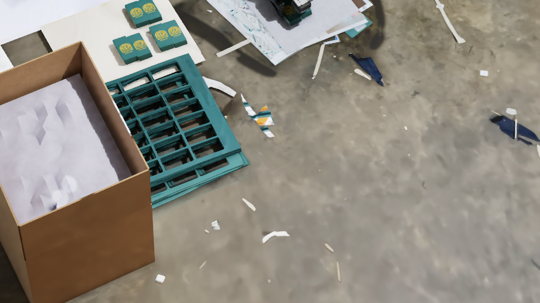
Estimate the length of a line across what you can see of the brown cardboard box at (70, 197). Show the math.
True size ≈ 57.0 cm
Opposite edges: (11, 68), (109, 282)
Apparent size = sqrt((109 - 11)^2 + (282 - 68)^2) = 235 px
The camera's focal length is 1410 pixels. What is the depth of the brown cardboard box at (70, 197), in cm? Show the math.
Distance from the camera = focal length * true size / apparent size = 1410 * 57.0 / 235 = 342.0 cm
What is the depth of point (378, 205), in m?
3.569
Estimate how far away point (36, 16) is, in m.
3.930
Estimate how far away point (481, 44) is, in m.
3.893
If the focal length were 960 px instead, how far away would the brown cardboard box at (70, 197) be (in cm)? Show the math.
Distance from the camera = focal length * true size / apparent size = 960 * 57.0 / 235 = 232.9 cm
